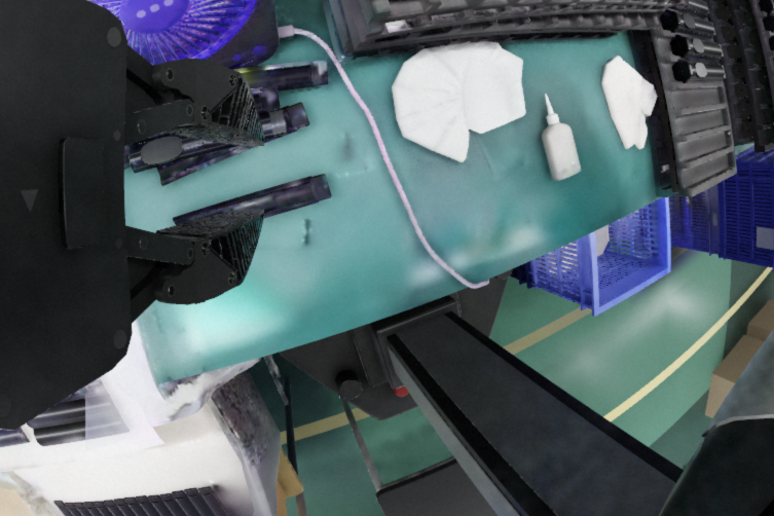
side shift to align with the point at column 171, row 316 = 123 mm to the left
three-part fingertip move to the point at column 190, row 406 = 129 mm to the left / 216 mm down / 73 mm forward
the point at column 171, row 316 camera distance = 292 mm
TCP correction for the point at column 426, row 201 = 87 mm to the right / 24 mm down
axial distance tip to the point at column 426, row 201 = 154 mm
Up or down in image to aim the jaws at the point at column 171, row 316 = Down
